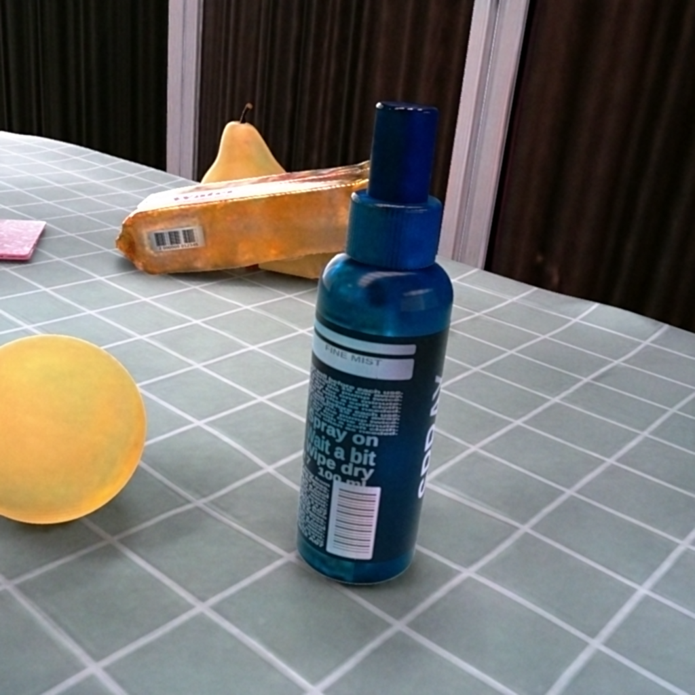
<question>Tell me which of the blue spray bottle at (359, 389) and the playing card at (21, 239) sits nearer to the lens.</question>
<answer>the blue spray bottle</answer>
<question>What distance is the golden snack package at (172, 242) from the camera at?</question>
<answer>52.9 cm</answer>
<question>What's the camera depth reading for the spot at pixel (500, 398)?</question>
<answer>41.4 cm</answer>
<question>Could you estimate how far the spot at pixel (668, 656) is from the camera?</question>
<answer>25.2 cm</answer>
